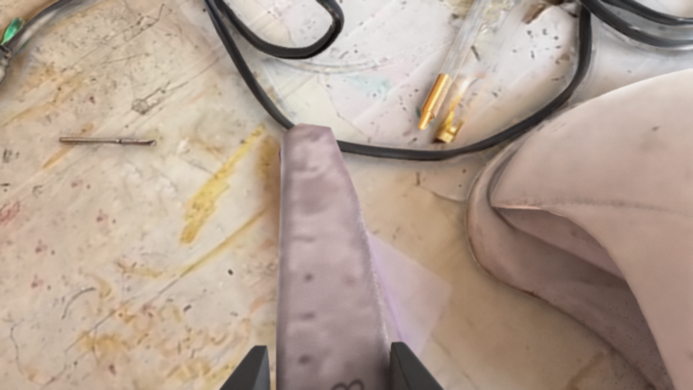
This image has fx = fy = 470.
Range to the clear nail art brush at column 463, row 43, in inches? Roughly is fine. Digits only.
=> 9
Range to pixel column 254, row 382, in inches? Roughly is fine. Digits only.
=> 3
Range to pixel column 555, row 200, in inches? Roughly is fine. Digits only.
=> 6
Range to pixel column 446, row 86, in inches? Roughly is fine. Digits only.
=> 8
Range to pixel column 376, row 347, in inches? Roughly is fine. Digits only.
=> 4
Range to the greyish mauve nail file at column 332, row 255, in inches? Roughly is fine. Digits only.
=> 5
